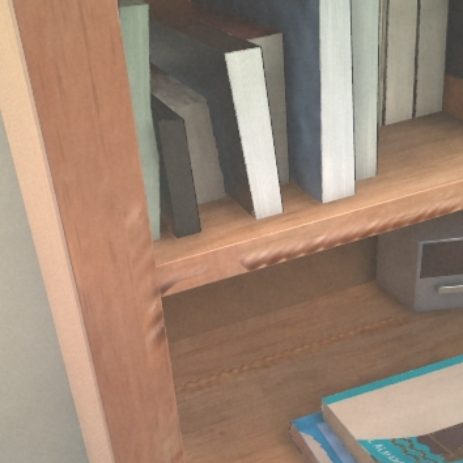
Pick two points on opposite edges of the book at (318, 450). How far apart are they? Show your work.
Actual size ≈ 3.7 cm
Opposite edges: (306, 460), (337, 438)
Size in the image = √((337 − 306)² + (460 − 438)²) = 38 px
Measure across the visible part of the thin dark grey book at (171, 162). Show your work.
Actual size ≈ 8.1 cm
Opposite edges: (162, 102), (183, 236)
Size in the image = √((183 − 162)² + (236 − 102)²) = 136 px
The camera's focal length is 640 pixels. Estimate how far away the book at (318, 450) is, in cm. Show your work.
Distance from the camera = focal length × actual size ÷ size in the image = 640 × 3.7 ÷ 38 = 62.3 cm
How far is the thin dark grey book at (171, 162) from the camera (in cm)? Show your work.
Distance from the camera = focal length × actual size ÷ size in the image = 640 × 8.1 ÷ 136 = 38.1 cm
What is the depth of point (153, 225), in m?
0.389
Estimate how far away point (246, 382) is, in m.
0.716
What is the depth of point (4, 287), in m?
0.759
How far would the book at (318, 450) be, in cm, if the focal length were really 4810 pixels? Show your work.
Distance from the camera = focal length × actual size ÷ size in the image = 4810 × 3.7 ÷ 38 = 468.3 cm
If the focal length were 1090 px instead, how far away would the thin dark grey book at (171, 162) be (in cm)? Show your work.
Distance from the camera = focal length × actual size ÷ size in the image = 1090 × 8.1 ÷ 136 = 64.9 cm
